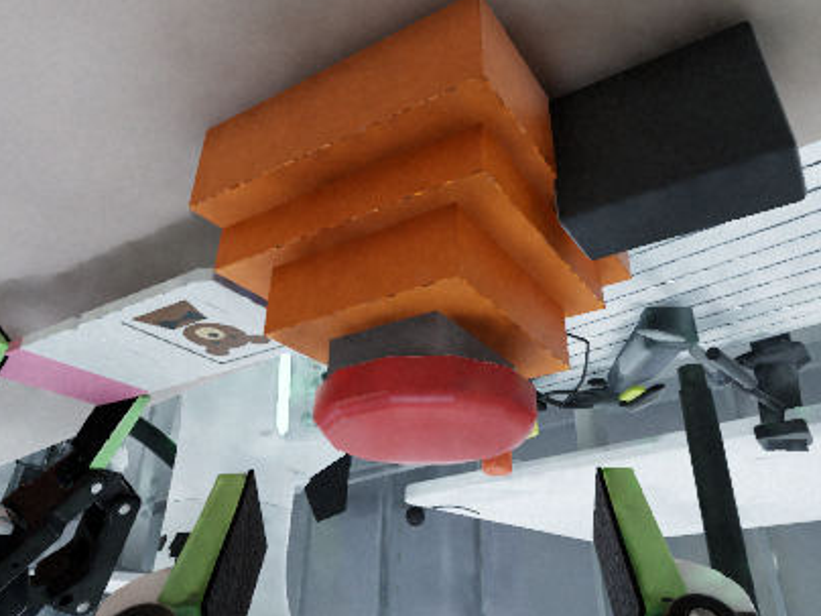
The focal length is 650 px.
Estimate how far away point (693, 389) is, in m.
0.470
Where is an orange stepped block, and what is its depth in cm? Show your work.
Position in the image: (519, 228)
Opposite edges: (266, 337), (772, 77)
Span in pixels = sqrt((772 - 266)^2 + (337 - 77)^2) = 569 px
Real span ≈ 13.5 cm
Distance = focal length * real span / span in pixels = 650 * 13.5 / 569 = 15.4 cm
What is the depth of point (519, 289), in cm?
17.2
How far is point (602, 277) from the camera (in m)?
0.213
